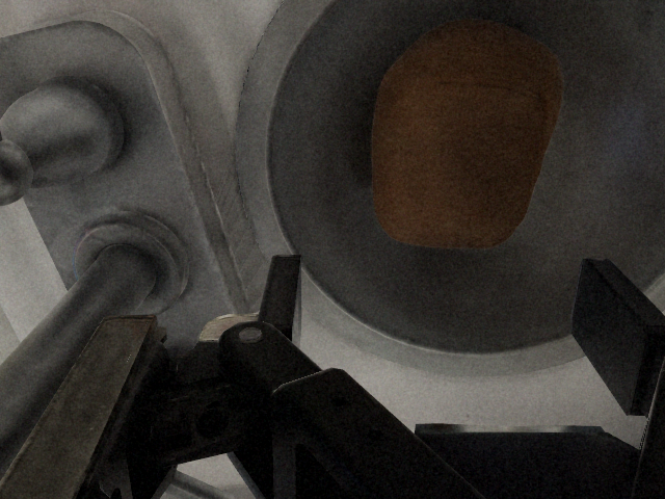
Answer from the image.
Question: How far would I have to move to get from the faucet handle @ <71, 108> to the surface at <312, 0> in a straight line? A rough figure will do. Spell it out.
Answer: three inches

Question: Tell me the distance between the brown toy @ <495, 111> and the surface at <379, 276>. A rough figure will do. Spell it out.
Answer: four inches

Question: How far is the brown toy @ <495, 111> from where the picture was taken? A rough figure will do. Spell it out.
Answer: seven inches

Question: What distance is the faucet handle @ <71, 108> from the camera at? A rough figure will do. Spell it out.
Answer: seven inches

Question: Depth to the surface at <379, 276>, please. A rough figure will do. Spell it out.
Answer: ten inches

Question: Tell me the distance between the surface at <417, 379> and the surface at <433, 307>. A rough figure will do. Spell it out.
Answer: one inch

